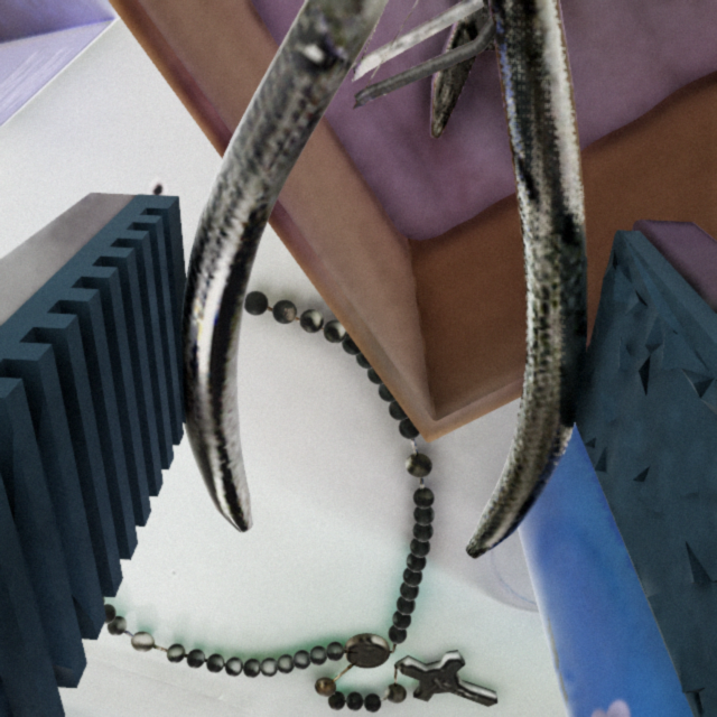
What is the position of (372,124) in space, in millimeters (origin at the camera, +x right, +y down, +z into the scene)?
(3, -54, 162)

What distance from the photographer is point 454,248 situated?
0.164m

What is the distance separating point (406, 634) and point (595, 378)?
0.236 meters

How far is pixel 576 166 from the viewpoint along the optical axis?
62 mm

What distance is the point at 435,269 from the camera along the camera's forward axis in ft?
0.526

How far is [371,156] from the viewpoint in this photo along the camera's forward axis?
0.164 metres

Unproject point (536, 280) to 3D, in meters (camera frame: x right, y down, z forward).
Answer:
(0.017, -0.007, 0.068)

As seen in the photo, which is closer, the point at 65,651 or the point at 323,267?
the point at 65,651

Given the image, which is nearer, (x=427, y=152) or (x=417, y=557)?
(x=427, y=152)

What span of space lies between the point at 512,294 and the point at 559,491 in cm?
10.2

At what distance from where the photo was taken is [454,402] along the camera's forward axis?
0.113m

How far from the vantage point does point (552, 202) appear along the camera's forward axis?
6.3 centimetres

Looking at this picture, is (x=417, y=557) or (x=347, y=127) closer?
(x=347, y=127)

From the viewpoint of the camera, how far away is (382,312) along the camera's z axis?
0.117 metres

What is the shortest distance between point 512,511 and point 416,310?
69 millimetres

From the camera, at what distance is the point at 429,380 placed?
0.402ft

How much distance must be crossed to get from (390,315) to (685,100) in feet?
0.291
